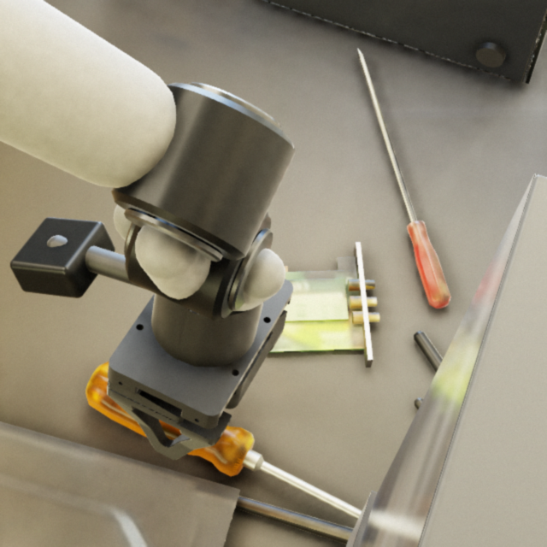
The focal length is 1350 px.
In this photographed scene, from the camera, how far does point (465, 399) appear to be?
0.388 metres

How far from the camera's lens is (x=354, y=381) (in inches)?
33.51

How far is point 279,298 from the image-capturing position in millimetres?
747

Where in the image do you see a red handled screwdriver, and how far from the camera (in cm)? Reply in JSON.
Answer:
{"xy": [442, 297], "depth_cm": 86.6}

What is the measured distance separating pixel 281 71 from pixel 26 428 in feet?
1.032

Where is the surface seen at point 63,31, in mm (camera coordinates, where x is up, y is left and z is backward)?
(95, 82, -529)

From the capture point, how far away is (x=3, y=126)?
1.738 feet

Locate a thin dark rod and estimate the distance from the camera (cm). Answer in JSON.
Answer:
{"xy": [297, 522], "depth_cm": 79.8}

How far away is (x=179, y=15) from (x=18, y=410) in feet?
1.049

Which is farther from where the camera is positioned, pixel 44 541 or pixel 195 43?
pixel 195 43

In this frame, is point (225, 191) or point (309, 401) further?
point (309, 401)

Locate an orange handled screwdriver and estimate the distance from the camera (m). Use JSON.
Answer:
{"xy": [240, 444], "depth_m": 0.796}

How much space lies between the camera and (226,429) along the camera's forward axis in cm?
80.4

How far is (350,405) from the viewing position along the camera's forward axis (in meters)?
0.843

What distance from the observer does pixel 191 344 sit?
0.697 meters

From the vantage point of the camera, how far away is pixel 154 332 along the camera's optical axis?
28.26 inches

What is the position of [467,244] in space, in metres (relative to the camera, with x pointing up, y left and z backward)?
(0.020, -0.130, -0.902)

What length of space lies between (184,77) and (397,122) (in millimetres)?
153

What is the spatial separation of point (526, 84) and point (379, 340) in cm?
23.4

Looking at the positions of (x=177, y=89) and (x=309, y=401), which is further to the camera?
(x=309, y=401)
